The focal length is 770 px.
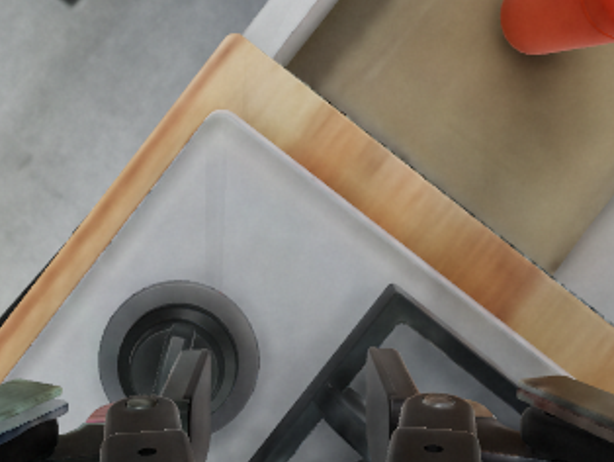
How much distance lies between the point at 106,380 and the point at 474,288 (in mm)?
118

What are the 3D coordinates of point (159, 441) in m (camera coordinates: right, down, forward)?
(-0.019, 0.028, 0.101)

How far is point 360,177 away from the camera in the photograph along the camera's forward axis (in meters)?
0.24

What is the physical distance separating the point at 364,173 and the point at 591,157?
141 millimetres

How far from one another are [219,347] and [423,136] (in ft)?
0.47

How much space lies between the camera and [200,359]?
0.531 ft

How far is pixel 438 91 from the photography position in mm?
322

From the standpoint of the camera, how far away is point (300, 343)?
235mm

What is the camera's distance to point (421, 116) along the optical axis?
322 mm

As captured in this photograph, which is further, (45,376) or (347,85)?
(347,85)

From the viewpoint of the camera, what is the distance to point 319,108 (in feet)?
0.79

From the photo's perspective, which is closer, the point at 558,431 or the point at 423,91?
the point at 558,431

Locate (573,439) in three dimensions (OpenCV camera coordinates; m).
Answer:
(0.039, 0.030, 0.114)

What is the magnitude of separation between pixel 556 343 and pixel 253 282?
0.10 meters

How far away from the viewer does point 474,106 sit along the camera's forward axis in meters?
0.33

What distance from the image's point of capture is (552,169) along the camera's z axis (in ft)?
1.10

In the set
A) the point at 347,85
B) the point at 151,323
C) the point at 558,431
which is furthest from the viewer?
the point at 347,85

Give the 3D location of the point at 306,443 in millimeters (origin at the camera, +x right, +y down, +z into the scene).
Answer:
(0, 65, 238)

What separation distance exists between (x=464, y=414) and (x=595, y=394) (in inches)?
0.79

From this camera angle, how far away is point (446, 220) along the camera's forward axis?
24.5 cm

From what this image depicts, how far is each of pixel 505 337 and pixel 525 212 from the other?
111 millimetres

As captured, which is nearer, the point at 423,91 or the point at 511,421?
the point at 511,421

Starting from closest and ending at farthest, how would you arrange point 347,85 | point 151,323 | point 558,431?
point 558,431
point 151,323
point 347,85
